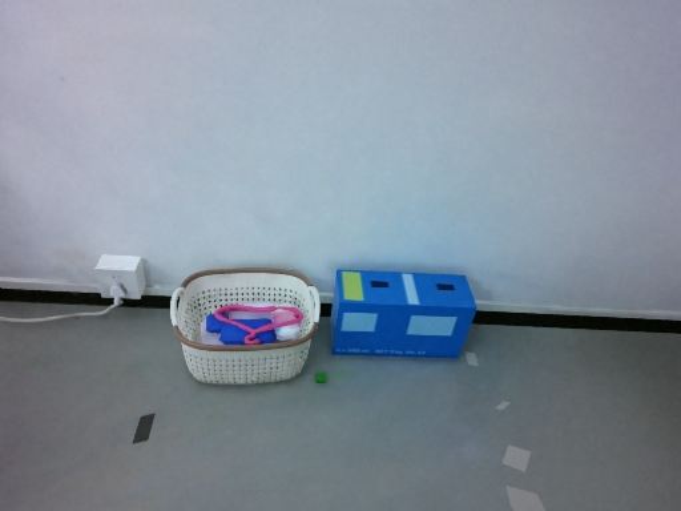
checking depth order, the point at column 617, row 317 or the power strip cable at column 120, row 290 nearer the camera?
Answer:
the power strip cable at column 120, row 290
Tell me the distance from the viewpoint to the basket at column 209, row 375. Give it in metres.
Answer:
1.079 m
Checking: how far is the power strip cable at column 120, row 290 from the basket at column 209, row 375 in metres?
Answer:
0.286 m
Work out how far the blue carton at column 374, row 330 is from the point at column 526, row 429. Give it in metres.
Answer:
0.383 m
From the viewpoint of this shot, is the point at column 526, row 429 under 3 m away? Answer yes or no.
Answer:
yes
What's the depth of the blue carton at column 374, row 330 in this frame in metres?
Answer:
1.176 m
